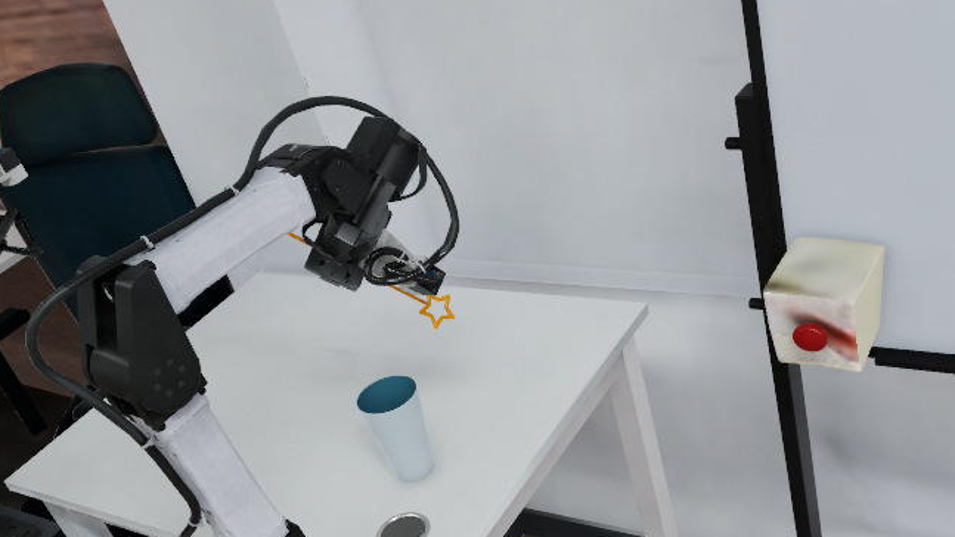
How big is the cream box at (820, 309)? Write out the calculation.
Physical size ≈ 13.5 cm
Edges: (817, 365), (826, 239)
Apparent size = √((826 - 817)² + (365 - 239)²) = 126 px
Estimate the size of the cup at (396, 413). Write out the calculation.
Physical size ≈ 13.8 cm
Edges: (379, 379), (427, 476)
Apparent size = √((427 - 379)² + (476 - 379)²) = 108 px
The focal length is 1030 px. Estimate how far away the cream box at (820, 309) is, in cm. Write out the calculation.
Distance from the camera = focal length × physical size / apparent size = 1030 × 13.5 / 126 = 110.4 cm
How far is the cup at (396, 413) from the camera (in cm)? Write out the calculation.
Distance from the camera = focal length × physical size / apparent size = 1030 × 13.8 / 108 = 131.6 cm
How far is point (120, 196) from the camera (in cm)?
206.5
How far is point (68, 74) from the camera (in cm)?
206.7
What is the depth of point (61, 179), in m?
2.11
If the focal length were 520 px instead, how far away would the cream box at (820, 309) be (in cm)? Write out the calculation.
Distance from the camera = focal length × physical size / apparent size = 520 × 13.5 / 126 = 55.7 cm
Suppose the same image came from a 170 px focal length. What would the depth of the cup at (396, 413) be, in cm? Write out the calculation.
Distance from the camera = focal length × physical size / apparent size = 170 × 13.8 / 108 = 21.7 cm
